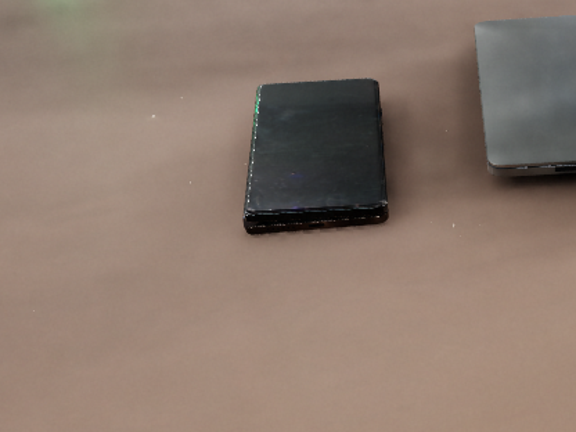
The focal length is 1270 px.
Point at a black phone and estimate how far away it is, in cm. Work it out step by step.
Location: (295, 175)
Endpoints: (249, 159), (383, 150)
Size in the image = sqrt((383 - 249)**2 + (159 - 150)**2) = 134 px
Real size ~ 7.0 cm
Distance from the camera = focal length * real size / size in the image = 1270 * 7.0 / 134 = 66.3 cm
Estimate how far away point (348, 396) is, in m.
0.506
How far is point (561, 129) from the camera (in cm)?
65.9
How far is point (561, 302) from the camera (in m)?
0.551
